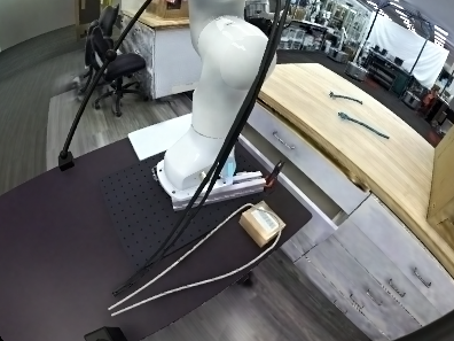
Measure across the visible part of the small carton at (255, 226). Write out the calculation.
Real size ≈ 7.5 cm
Edges: (248, 233), (270, 214)
Apparent size = √((270 - 248)² + (233 - 214)²) = 29 px
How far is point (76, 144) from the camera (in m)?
1.422
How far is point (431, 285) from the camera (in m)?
0.463
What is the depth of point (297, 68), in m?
1.154
